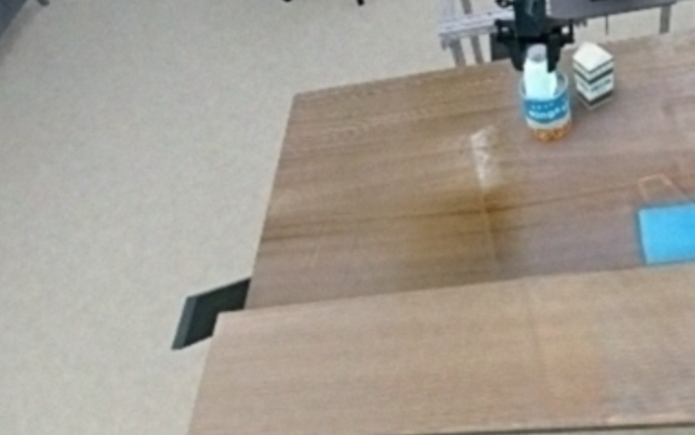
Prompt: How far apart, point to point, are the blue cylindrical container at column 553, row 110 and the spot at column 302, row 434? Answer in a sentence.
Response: I get 503 mm.

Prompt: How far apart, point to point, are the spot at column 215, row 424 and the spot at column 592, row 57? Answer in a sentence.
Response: I get 632 mm.

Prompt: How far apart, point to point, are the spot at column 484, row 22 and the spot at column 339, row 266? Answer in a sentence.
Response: I get 520 mm.

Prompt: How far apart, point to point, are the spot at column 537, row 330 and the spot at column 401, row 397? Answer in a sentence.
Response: I get 147 mm.

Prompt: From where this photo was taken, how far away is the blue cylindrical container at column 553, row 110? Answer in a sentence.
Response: That's 765 mm.

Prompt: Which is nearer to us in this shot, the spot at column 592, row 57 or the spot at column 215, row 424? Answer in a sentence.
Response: The spot at column 215, row 424 is closer.

